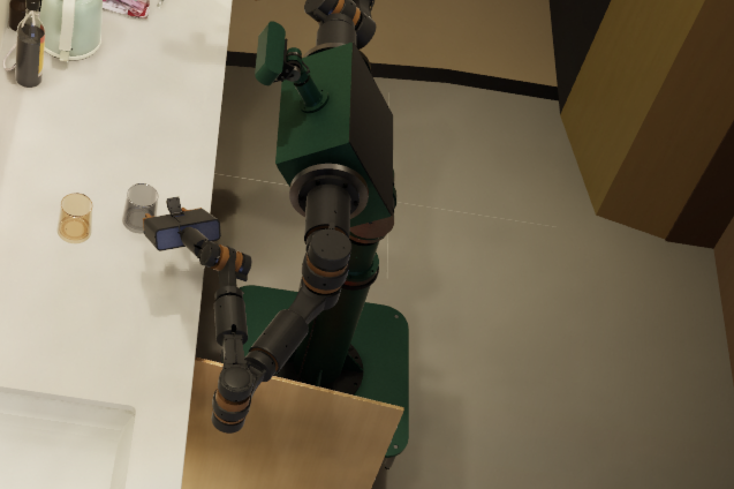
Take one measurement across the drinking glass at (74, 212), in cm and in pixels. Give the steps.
Actual size ≈ 11.1 cm
Edge pixels: (73, 243), (75, 192)
Size in pixels = sqrt((75 - 73)^2 + (243 - 192)^2) = 51 px
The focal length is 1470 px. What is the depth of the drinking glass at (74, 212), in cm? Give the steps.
Distance from the camera = focal length * actual size / size in pixels = 1470 * 11.1 / 51 = 319.9 cm
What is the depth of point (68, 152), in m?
3.413
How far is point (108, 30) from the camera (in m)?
3.693
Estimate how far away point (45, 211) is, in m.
3.292
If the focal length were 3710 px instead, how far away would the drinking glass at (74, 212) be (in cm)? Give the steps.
Distance from the camera = focal length * actual size / size in pixels = 3710 * 11.1 / 51 = 807.5 cm
